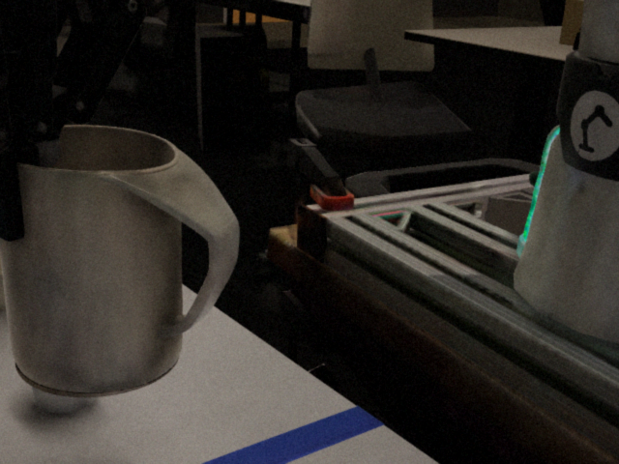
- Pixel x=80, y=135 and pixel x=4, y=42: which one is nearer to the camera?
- Pixel x=4, y=42, I think.
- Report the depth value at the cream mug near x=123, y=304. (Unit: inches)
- 13.5 inches from the camera.
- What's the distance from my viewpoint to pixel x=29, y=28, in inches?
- The camera is 11.9 inches from pixel x=29, y=28.
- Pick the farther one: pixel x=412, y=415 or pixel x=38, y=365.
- That would be pixel x=412, y=415.
